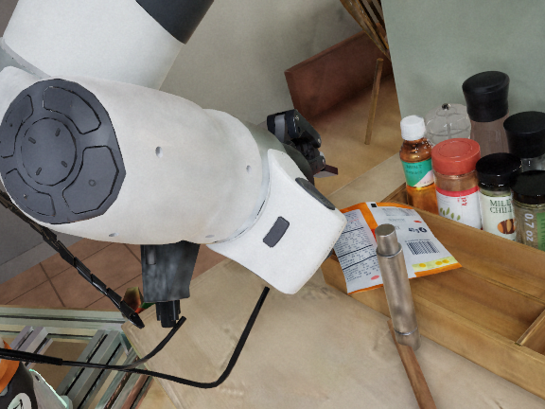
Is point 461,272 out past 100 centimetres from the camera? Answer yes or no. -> no
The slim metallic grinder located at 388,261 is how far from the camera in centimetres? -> Approximately 56.1 centimetres.
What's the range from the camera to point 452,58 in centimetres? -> 81.0 centimetres or so.
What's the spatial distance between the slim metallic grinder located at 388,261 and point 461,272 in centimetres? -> Approximately 12.4 centimetres.
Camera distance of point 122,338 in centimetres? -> 87.1 centimetres.
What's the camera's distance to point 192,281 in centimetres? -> 83.5 centimetres from the camera.
